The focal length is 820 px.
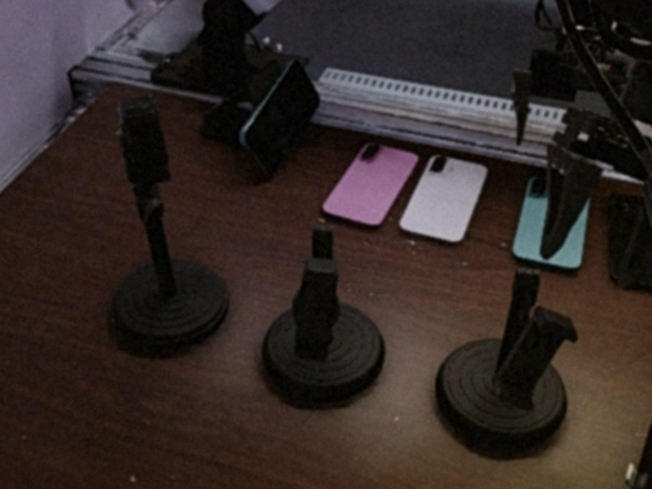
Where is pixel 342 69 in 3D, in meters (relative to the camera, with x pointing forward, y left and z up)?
(1.152, -0.023, 0.246)

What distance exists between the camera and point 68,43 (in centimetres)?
112.7

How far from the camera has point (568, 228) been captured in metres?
0.545

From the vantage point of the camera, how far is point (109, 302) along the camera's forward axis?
0.815m

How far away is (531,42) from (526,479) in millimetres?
748

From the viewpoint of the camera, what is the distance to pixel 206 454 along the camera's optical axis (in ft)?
2.248

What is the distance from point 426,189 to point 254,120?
0.213 meters

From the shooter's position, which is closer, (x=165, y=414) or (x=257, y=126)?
(x=165, y=414)

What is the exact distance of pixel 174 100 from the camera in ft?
3.586

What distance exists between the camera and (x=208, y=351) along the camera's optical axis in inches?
30.26

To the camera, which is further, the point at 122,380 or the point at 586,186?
the point at 122,380

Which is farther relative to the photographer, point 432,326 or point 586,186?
point 432,326

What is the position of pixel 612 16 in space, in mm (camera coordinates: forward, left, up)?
(466, -163, 130)

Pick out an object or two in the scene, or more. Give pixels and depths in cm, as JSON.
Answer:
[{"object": "black round base stand", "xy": [149, 302], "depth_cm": 78.6}, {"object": "pink phone", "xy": [365, 179], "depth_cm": 95.4}, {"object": "phone stand", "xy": [226, 126], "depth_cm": 103.3}, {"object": "white slab", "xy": [446, 211], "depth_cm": 91.2}]

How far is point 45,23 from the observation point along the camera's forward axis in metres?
1.068

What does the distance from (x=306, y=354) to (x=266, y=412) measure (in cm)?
12.2

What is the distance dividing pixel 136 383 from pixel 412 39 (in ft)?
2.341

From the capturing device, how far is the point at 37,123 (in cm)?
110.1
